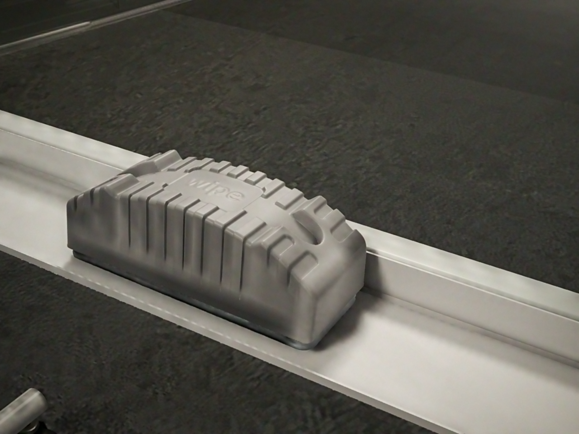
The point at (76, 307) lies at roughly 1454 mm from the camera.
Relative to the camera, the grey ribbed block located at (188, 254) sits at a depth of 348 mm.
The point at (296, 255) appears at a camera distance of 329 mm.
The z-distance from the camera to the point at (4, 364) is 1302 mm.
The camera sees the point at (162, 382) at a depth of 1289 mm.
